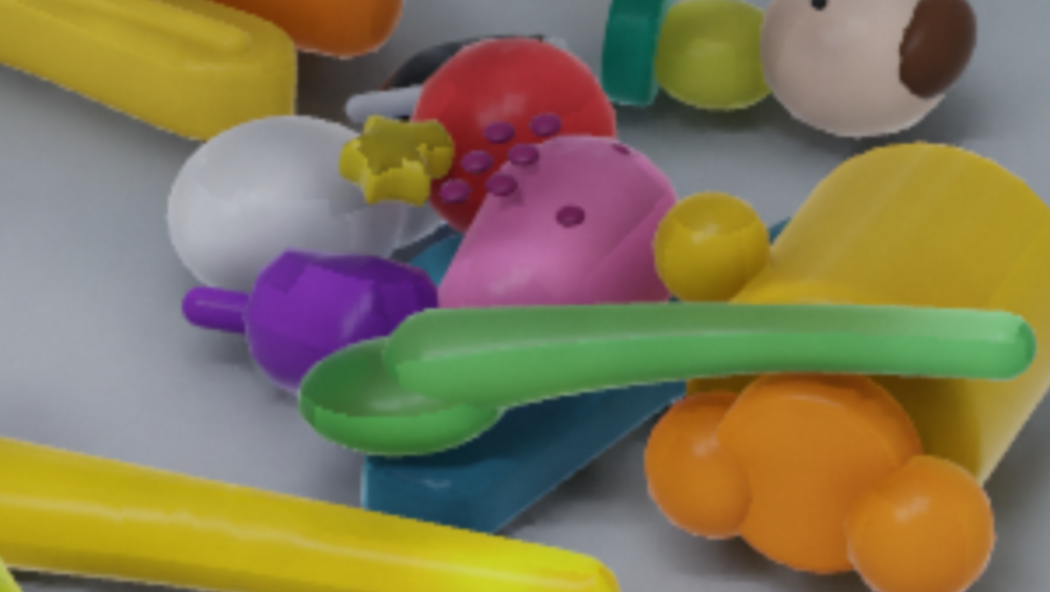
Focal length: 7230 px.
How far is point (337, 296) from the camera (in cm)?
99.3
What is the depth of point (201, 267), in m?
1.02
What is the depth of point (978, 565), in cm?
94.6
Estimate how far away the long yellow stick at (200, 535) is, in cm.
99.5
